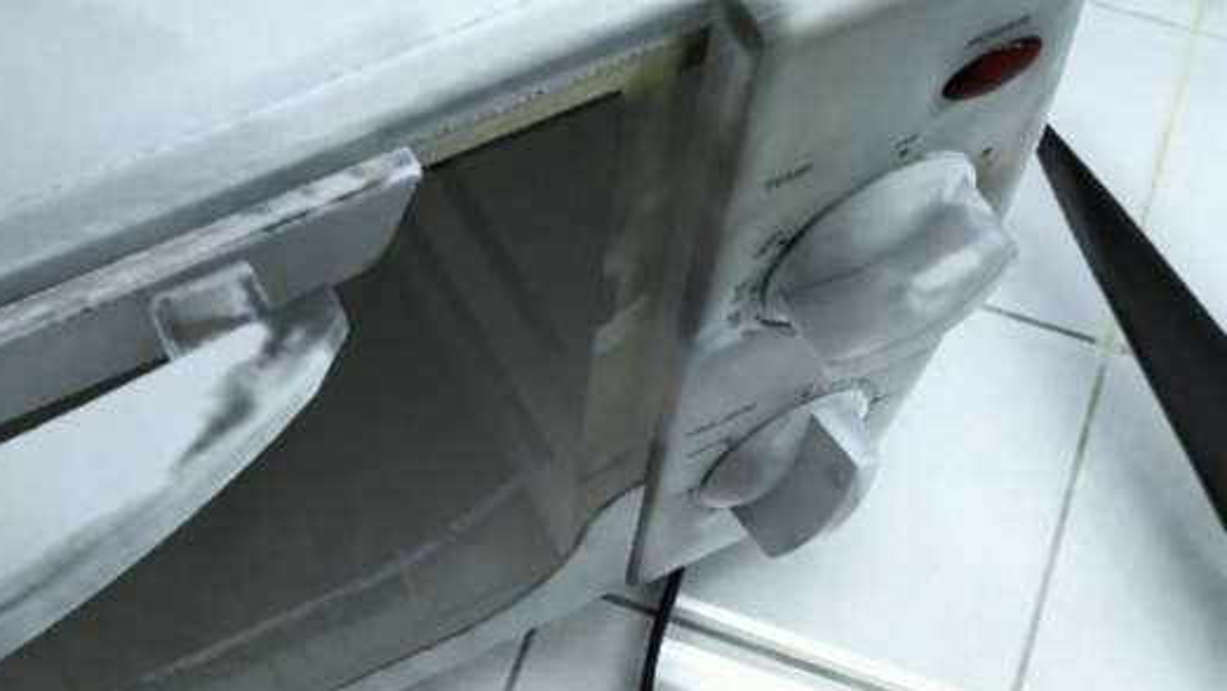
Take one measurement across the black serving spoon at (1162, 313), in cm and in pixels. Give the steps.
Real size: about 1.9 cm
Endpoints: (1123, 334), (1196, 296)
Size in the image = sqrt((1196 - 1123)^2 + (334 - 296)^2) = 82 px
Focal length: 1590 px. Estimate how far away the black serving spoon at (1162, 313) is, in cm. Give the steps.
Distance = focal length * real size / size in the image = 1590 * 1.9 / 82 = 36.8 cm
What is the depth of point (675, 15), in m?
0.20
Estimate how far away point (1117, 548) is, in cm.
38.6
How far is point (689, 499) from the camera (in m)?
0.33
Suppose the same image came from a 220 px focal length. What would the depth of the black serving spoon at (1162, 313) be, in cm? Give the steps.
Distance = focal length * real size / size in the image = 220 * 1.9 / 82 = 5.1 cm
